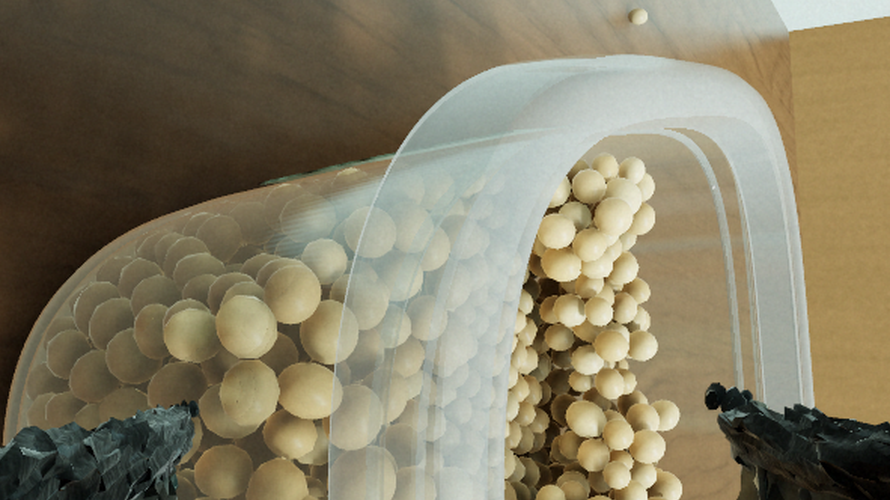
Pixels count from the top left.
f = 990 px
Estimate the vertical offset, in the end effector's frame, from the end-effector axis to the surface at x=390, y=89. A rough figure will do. 2 centimeters up
